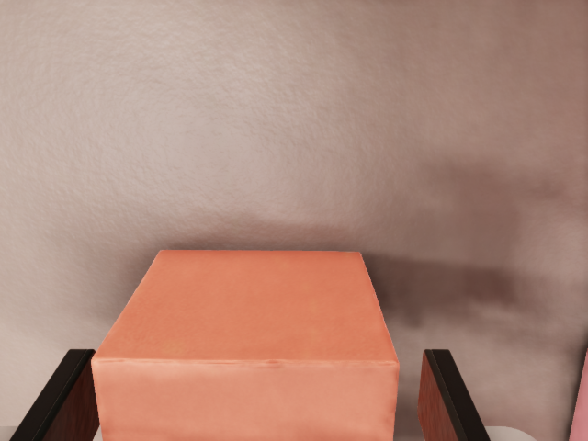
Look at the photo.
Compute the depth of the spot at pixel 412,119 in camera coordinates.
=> It's 15.4cm away.
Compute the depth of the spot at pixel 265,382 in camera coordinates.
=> It's 11.3cm away.
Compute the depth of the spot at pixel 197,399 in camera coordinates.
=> It's 11.4cm away.
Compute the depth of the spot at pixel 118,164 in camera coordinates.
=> It's 15.9cm away.
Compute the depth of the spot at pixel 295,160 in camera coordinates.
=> It's 15.8cm away.
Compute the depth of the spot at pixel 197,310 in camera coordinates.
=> It's 13.2cm away.
